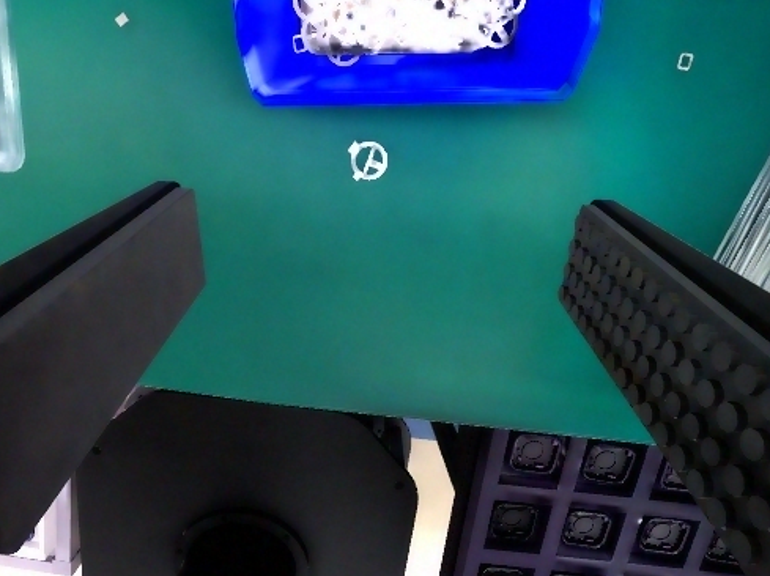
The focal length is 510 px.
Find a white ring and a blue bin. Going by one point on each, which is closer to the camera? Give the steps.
White ring: at (380, 167), depth ~ 23.3 cm
Blue bin: at (550, 51), depth ~ 18.8 cm
Depths: 18.8 < 23.3
Answer: blue bin
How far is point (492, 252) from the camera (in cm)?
24.6
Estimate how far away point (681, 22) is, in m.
0.215
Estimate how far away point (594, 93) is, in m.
0.224
